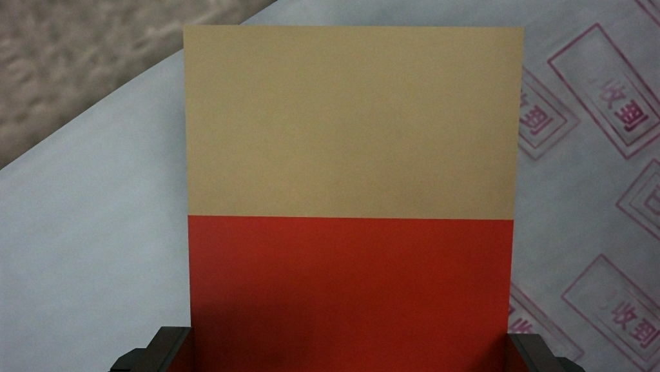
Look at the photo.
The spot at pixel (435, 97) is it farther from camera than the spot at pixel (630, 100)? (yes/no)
no
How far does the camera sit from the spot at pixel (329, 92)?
14.1 cm
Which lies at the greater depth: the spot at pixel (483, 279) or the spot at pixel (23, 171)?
the spot at pixel (23, 171)
